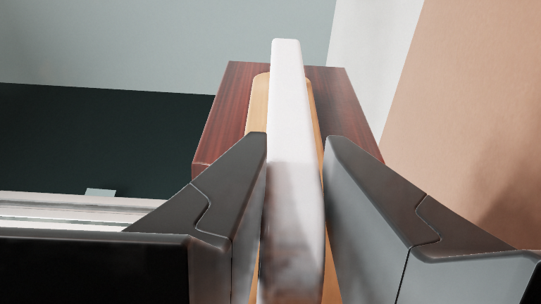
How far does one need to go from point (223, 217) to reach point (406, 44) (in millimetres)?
610

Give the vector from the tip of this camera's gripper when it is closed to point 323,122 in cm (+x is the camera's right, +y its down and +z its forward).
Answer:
(2.1, -1.5, 11.7)

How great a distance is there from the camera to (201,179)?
0.081 meters

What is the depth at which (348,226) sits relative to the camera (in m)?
0.089

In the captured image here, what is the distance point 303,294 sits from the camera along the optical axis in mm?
95

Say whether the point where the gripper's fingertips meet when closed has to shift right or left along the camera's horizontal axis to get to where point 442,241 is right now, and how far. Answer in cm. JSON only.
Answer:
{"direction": "right", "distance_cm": 1.9}

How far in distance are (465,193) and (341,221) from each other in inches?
12.95

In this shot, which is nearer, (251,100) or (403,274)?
(403,274)

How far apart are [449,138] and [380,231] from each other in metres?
0.386

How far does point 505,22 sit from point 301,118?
0.876 feet

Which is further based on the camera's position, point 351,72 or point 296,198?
point 351,72

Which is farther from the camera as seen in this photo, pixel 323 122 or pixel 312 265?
pixel 323 122

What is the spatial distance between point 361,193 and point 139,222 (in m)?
0.038

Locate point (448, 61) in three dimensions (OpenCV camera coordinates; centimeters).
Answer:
(16.6, -8.4, 44.3)

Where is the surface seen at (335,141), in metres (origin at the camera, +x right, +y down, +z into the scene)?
(0.014, -0.002, 0.105)

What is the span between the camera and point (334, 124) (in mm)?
229

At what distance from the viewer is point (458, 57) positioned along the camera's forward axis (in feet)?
1.378

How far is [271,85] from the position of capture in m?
0.166

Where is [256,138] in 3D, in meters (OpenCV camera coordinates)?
(-0.003, -0.003, 0.103)

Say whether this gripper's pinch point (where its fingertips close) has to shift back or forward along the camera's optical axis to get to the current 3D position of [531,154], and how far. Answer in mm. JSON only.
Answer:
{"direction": "forward", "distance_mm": 181}

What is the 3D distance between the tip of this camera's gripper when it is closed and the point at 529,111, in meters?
0.246

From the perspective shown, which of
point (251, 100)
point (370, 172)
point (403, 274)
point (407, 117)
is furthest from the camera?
point (407, 117)

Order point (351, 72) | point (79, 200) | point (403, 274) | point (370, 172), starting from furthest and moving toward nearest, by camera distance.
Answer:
point (351, 72) > point (79, 200) > point (370, 172) > point (403, 274)

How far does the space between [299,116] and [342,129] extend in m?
0.087

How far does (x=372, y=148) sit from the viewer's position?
20.8 centimetres

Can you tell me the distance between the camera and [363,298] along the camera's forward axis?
8.2 cm

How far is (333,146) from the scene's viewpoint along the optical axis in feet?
0.334
